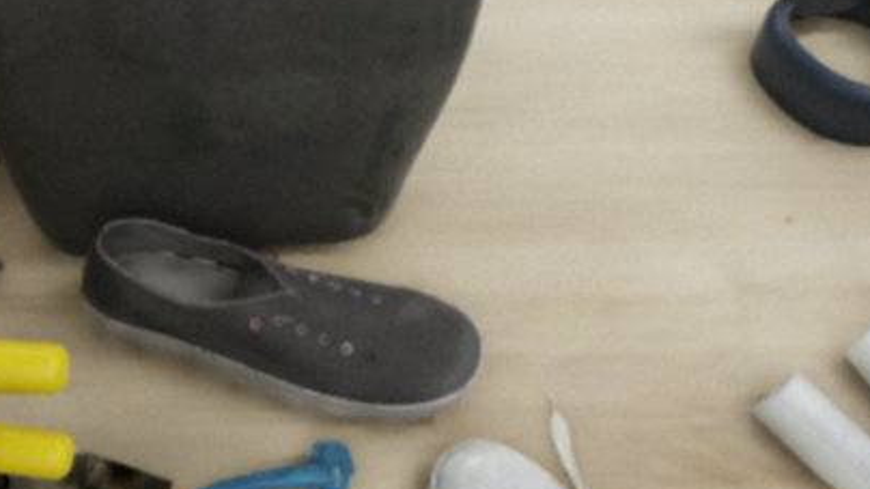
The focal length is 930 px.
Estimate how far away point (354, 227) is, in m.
0.611
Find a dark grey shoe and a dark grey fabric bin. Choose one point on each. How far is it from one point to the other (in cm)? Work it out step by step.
Dark grey shoe: pixel (287, 347), depth ~ 52.9 cm
Dark grey fabric bin: pixel (289, 1), depth ~ 46.1 cm
Gap across the image ~ 18.2 cm
Depth gap = 52.9 - 46.1 = 6.8 cm
Total distance = sqrt(gap across the image**2 + depth gap**2) = sqrt(18.2**2 + 6.8**2) = 19.4 cm
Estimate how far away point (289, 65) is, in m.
0.491
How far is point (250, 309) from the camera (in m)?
0.524
